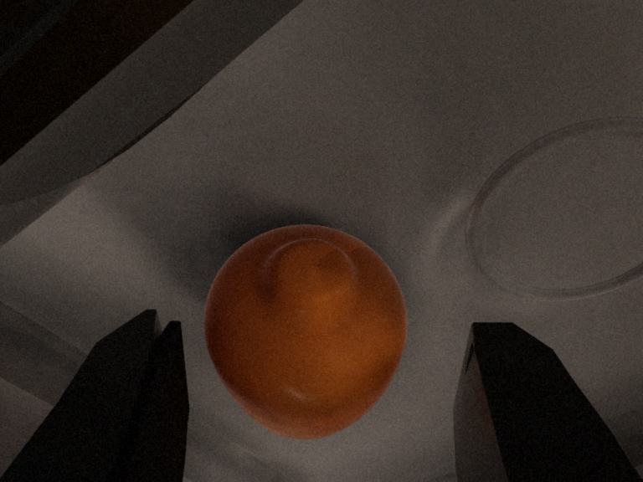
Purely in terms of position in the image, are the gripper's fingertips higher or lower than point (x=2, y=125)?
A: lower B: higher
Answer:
A
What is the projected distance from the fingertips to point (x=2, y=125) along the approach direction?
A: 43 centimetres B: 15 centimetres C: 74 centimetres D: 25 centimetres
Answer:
B
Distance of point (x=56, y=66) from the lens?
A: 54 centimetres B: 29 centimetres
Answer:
B
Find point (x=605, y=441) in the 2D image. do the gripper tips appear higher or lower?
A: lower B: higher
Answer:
B
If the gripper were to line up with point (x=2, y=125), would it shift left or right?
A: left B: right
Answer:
A
